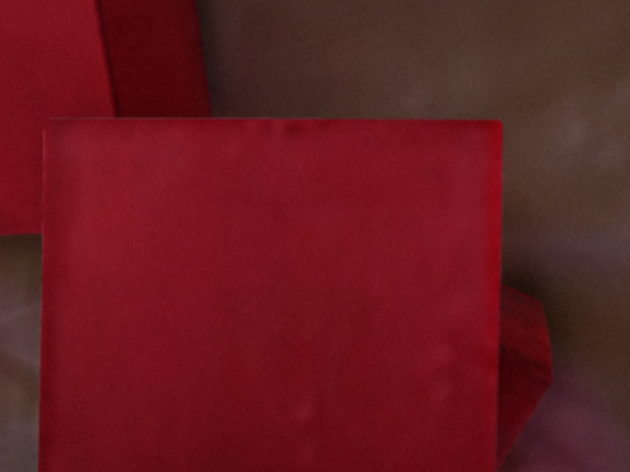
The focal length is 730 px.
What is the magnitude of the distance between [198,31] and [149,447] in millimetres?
122

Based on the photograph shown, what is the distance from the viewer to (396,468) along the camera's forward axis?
106mm

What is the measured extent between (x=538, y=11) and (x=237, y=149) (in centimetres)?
10.4

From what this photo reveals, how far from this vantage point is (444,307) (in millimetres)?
106

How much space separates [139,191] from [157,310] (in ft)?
0.06

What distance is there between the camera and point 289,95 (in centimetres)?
19.3

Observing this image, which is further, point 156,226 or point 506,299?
point 506,299

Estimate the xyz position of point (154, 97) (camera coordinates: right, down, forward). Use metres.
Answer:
(-0.036, -0.031, 0.163)

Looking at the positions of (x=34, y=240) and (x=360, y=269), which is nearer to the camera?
(x=360, y=269)

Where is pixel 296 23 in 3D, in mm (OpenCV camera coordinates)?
(-5, -55, 188)

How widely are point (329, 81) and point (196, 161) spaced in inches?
3.66

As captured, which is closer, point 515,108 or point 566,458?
point 515,108

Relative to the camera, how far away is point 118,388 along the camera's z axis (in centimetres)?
10.4

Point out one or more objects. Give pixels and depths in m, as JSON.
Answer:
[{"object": "red box", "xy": [354, 275], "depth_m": 0.106}]

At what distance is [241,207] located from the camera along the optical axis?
10.5 centimetres

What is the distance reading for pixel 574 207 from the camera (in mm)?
187

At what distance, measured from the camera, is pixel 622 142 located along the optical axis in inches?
7.12

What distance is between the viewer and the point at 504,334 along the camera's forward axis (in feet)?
0.53
